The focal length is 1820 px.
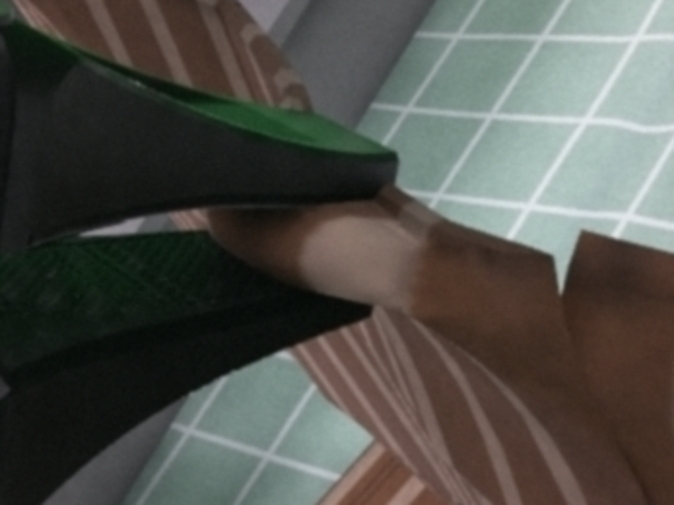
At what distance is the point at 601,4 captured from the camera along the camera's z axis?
69.3 centimetres

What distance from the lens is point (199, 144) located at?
0.225 meters

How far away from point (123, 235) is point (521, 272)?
0.199ft

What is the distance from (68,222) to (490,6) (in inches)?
21.44

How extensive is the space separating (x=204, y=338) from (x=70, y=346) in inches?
0.94

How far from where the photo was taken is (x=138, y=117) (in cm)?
21.5

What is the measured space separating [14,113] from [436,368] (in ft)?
0.408

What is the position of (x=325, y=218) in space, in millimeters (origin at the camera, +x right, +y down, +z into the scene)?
(-2, -5, 244)

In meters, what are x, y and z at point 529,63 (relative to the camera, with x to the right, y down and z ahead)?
(0.073, -0.072, 0.697)

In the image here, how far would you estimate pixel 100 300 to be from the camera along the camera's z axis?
0.238 meters

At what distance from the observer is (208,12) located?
0.366 metres

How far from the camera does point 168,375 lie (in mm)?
235

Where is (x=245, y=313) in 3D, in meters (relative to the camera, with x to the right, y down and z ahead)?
(-0.012, 0.008, 0.243)

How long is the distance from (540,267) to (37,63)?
0.241 feet

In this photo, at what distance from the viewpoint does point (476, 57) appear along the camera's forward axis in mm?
721

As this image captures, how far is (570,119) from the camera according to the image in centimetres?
66.1

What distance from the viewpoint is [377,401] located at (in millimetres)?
443
